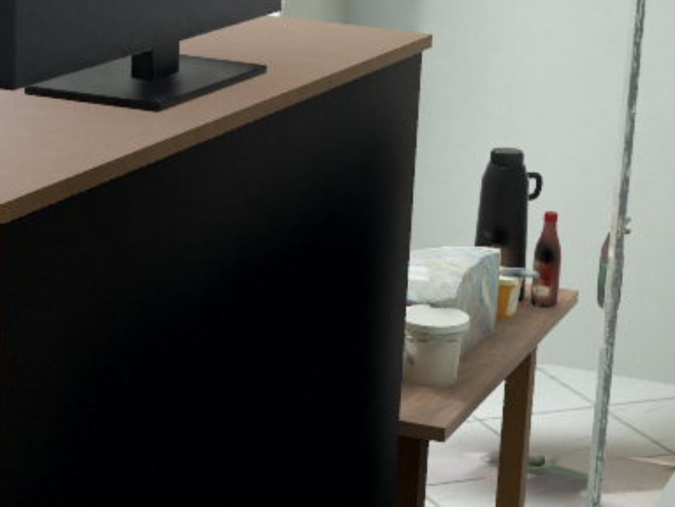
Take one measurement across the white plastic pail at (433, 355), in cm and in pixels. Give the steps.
Physical span ≈ 9.4 cm
Edges: (432, 387), (434, 334)
Span in the image = √((434 - 432)² + (387 - 334)²) = 53 px
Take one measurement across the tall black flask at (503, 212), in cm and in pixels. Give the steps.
Physical span ≈ 9.8 cm
Edges: (478, 207), (527, 218)
Span in the image = √((527 - 478)² + (218 - 207)²) = 50 px
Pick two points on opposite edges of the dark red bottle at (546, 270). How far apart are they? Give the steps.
Physical span ≈ 19.1 cm
Edges: (543, 307), (551, 211)
Span in the image = √((551 - 543)² + (307 - 211)²) = 96 px
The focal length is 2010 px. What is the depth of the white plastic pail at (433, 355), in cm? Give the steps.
Depth = focal length · physical span / span in the image = 2010 · 9.4 / 53 = 356.5 cm
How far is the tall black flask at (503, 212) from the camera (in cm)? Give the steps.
Depth = focal length · physical span / span in the image = 2010 · 9.8 / 50 = 394.0 cm
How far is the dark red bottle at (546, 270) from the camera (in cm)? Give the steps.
Depth = focal length · physical span / span in the image = 2010 · 19.1 / 96 = 399.9 cm
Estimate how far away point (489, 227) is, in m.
3.903
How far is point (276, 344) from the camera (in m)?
2.648
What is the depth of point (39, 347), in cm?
203.0
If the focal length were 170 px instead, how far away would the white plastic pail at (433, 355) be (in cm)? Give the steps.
Depth = focal length · physical span / span in the image = 170 · 9.4 / 53 = 30.2 cm
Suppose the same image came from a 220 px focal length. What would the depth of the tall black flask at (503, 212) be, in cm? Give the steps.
Depth = focal length · physical span / span in the image = 220 · 9.8 / 50 = 43.1 cm
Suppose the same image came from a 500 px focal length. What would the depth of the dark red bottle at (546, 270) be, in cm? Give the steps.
Depth = focal length · physical span / span in the image = 500 · 19.1 / 96 = 99.5 cm
